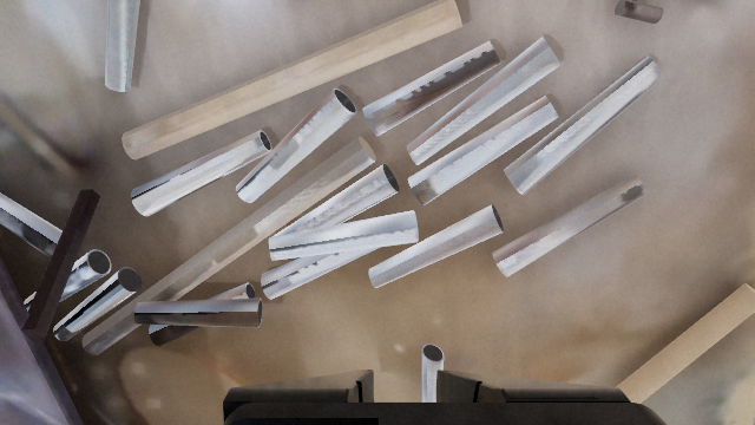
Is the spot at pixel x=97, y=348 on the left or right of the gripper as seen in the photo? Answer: left
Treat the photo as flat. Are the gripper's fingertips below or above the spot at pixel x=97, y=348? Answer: below
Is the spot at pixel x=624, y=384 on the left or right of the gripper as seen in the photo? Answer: right
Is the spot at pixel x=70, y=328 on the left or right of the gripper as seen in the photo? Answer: left
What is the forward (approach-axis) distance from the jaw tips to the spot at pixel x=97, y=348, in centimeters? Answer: 0.9 cm
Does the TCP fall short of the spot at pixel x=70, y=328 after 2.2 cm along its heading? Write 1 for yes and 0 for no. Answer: 0
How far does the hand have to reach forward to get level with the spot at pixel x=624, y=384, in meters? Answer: 0.008 m
